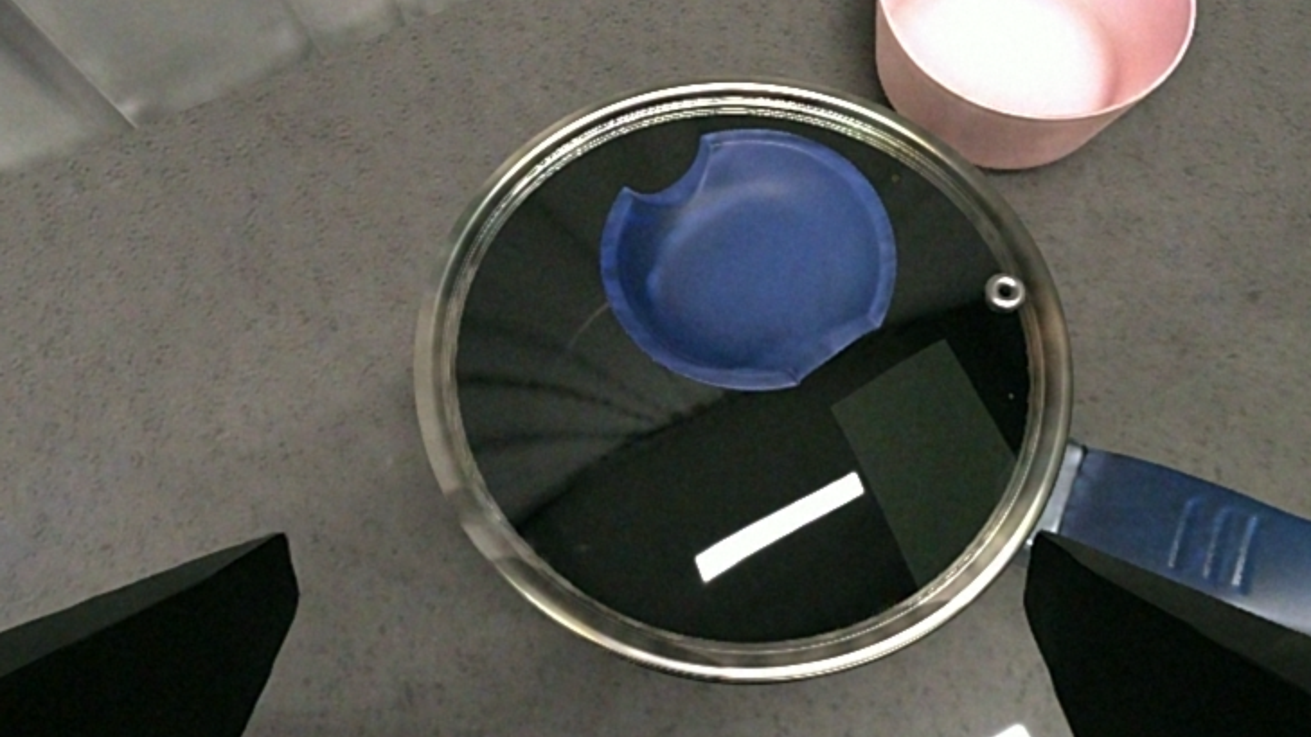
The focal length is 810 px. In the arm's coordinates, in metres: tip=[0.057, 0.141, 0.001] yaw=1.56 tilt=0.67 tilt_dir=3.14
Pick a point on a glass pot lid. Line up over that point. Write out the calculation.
Glass pot lid: at (696, 311)
Going straight down, the gripper lands at: (680, 629)
Offset right in the image ≈ 0.003 m
Offset up in the image ≈ 0.065 m
Image right, in the arm's axes = (cos(yaw), sin(yaw)) = (cos(1.56), sin(1.56)) = (0.011, 1.000)
Image up, in the arm's axes = (-sin(yaw), cos(yaw)) = (-1.000, 0.011)
Move = offset right * image right + offset up * image up = 0.003 * (0.011, 1.000) + 0.065 * (-1.000, 0.011) = (-0.065, 0.004) m
Target = tip + move = (0.057, 0.141) + (-0.065, 0.004) = (-0.008, 0.145) m
Distance to move = sqrt((-0.065)^2 + 0.004^2) = 0.065 m
Lined up before the move (within 0.02 m)? 0.065 >= 0.02, so no
